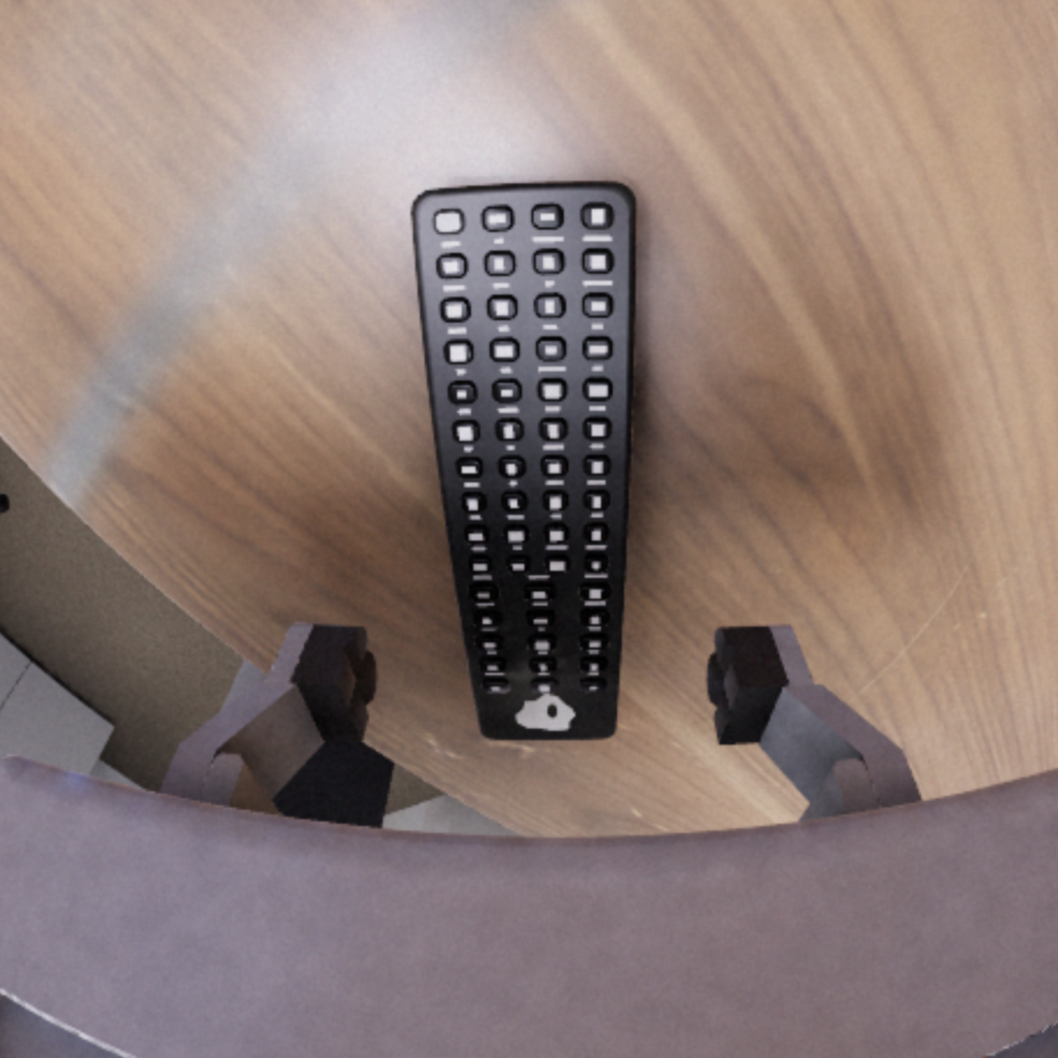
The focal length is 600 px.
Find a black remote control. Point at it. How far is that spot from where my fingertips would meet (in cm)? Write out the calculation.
Where the fingertips would meet: at (539, 646), depth ≈ 11.7 cm
Black remote control: at (532, 302), depth ≈ 11.5 cm
Ahead = object depth - fingertip depth = 11.5 - 11.7 = -0.2 cm
Right of the fingertips ≈ -0.2 cm
Down from the fingertips ≈ -6.9 cm
Distance = sqrt(ahead^2 + right^2 + down^2) = sqrt((-0.2)^2 + (-0.2)^2 + (-6.9)^2) = 6.9 cm
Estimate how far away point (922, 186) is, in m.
0.109
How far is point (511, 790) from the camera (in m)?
0.254
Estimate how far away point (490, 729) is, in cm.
19.1
